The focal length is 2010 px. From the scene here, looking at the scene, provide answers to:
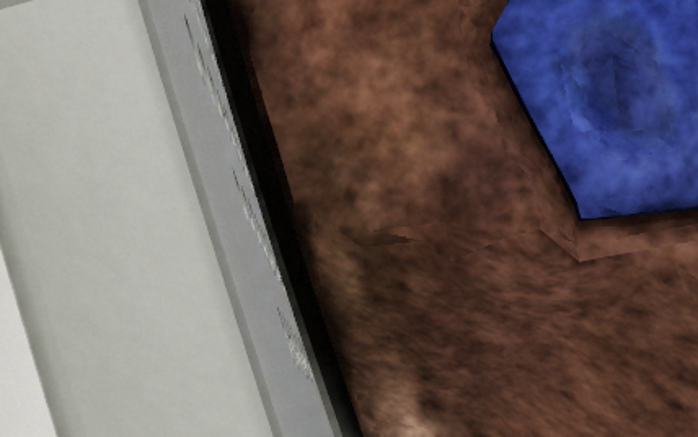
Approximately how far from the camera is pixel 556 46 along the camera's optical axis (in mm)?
223

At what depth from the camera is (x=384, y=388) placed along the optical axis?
0.254m

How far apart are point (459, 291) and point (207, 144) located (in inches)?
4.40

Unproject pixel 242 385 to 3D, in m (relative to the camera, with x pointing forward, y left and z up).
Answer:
(0.090, 0.005, -0.007)

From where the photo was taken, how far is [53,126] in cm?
9.1

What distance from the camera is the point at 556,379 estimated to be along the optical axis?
0.802ft

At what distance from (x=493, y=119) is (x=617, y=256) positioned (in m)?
0.020

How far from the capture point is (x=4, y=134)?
3.58 inches

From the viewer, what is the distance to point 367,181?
0.227 m

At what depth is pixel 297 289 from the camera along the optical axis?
10.65 inches

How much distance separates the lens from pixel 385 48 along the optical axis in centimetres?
22.4

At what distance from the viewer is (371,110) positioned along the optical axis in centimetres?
22.6

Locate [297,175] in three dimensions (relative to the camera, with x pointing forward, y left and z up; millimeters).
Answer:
(228, 6, 5)

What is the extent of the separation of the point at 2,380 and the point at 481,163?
9.5cm

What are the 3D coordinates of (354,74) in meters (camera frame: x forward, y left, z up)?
(0.225, -0.001, 0.016)
